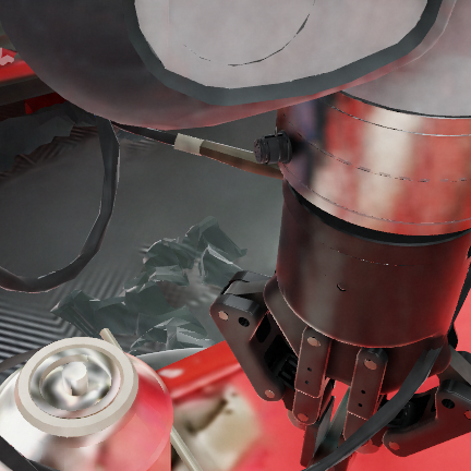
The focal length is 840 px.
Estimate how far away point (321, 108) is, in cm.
25.5
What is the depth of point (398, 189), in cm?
25.8
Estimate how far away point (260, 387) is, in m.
0.394
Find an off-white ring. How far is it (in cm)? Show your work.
Position in the image: (87, 424)
Edges: (15, 387), (138, 387)
Span in the image = 138 − 15 = 123 px
True span ≈ 4.1 cm
Distance from the camera = focal length × true span / span in the image = 840 × 4.1 / 123 = 28.0 cm
